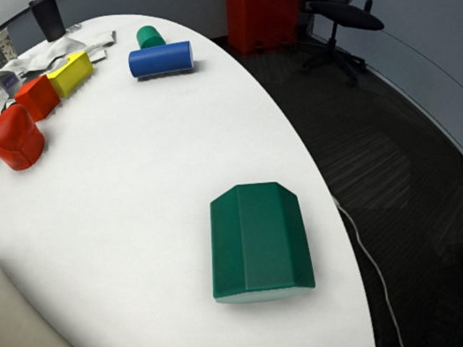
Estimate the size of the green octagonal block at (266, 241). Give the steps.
Physical size: about 3.7 cm
Opposite edges: (211, 246), (307, 238)
Size in the image = sqrt((307 - 211)^2 + (246 - 238)^2) = 96 px
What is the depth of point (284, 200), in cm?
8.4
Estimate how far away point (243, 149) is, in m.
0.15
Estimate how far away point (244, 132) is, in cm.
15.5
